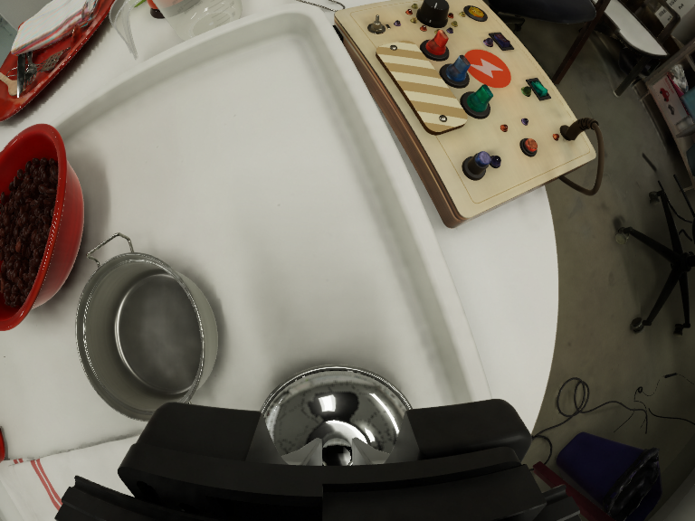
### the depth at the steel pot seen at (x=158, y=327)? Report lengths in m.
0.182 m.

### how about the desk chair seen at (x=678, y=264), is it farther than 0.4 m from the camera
Yes.

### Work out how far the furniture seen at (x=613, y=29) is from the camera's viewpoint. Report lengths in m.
0.647 m.

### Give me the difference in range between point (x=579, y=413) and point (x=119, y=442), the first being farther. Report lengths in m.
0.734 m.

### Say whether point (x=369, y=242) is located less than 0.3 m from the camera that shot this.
Yes.

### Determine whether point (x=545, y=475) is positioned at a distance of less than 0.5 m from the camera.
No.

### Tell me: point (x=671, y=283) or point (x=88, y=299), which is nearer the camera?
Point (x=88, y=299).

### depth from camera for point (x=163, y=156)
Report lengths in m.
0.203 m.

